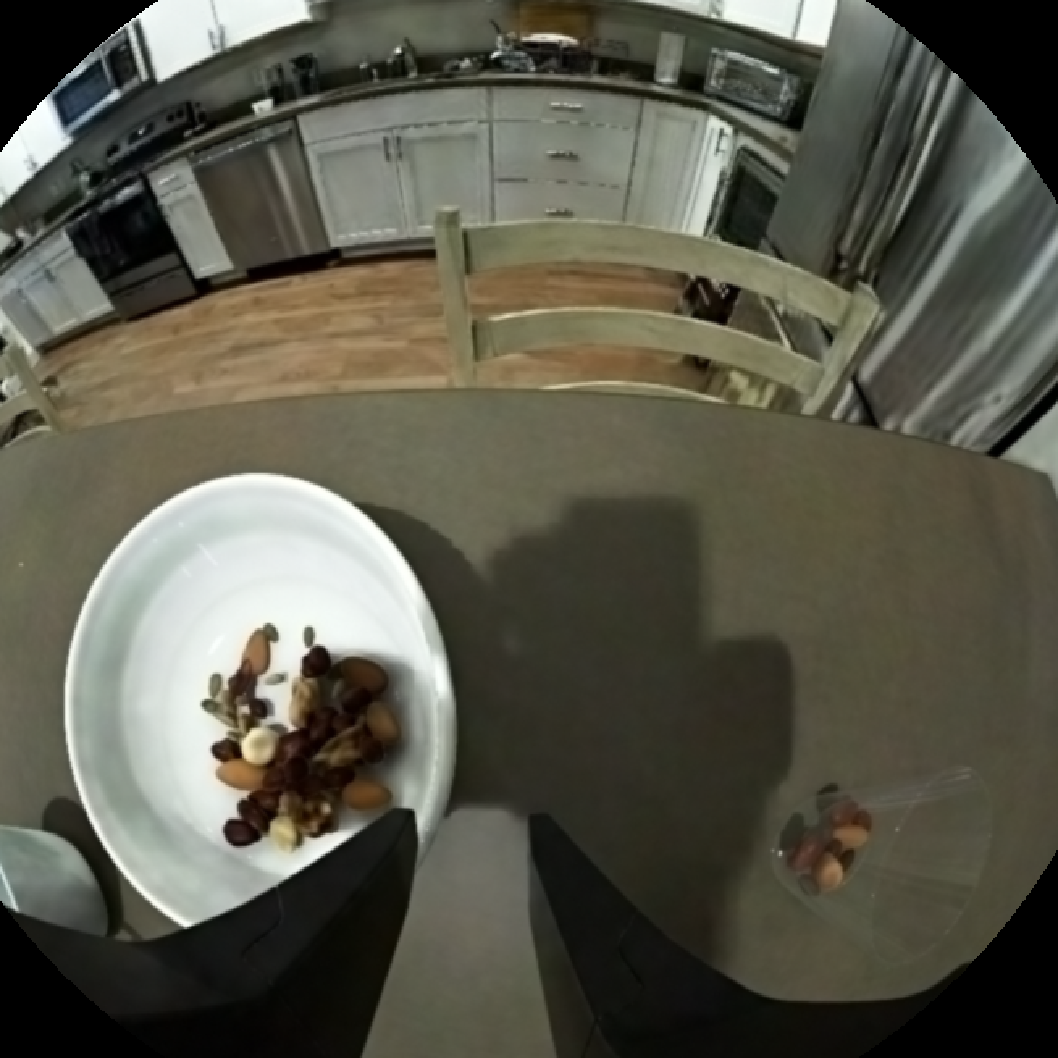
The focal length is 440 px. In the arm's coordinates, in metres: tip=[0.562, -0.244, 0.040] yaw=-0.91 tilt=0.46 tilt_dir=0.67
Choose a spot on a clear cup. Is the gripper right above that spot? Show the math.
Clear cup: pixel (855, 866)
Where the gripper would land: (493, 776)
Gap right in the picture ≈ 0.118 m
Gap up in the picture ≈ -0.041 m
Picture right, in the arm's axes = (cos(yaw), sin(yaw)) = (cos(-0.91), sin(-0.91)) = (0.614, -0.790)
Picture up, in the arm's axes = (-sin(yaw), cos(yaw)) = (0.790, 0.614)
Move = gap right × picture right + gap up × picture up = 0.118 × (0.614, -0.790) + (-0.041) × (0.790, 0.614) = (0.040, -0.118) m
Target = tip + move = (0.562, -0.244) + (0.040, -0.118) = (0.602, -0.362) m
Length of the move = √(0.040² + (-0.118)²) = 0.125 m
Lined up (within 0.02 m)? 0.125 ≥ 0.02, so no
